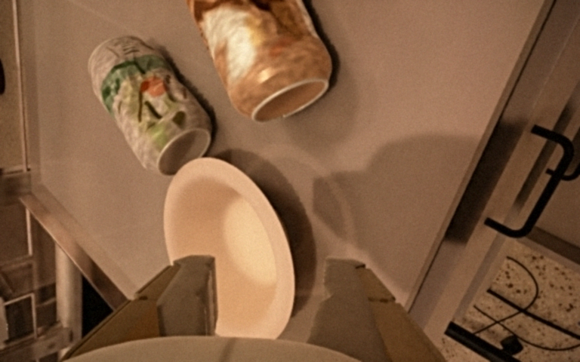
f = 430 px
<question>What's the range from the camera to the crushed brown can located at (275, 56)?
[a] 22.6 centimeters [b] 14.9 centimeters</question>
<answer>a</answer>
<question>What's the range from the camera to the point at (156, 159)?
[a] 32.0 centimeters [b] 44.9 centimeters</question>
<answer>a</answer>
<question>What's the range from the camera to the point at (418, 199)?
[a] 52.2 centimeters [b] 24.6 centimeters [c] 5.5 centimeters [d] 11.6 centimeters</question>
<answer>b</answer>
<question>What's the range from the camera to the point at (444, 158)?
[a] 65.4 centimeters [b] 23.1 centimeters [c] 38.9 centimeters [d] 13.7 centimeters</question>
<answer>b</answer>
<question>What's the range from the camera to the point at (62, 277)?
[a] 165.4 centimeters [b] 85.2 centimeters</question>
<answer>b</answer>
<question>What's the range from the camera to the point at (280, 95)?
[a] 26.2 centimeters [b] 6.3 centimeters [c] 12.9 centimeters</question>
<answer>a</answer>
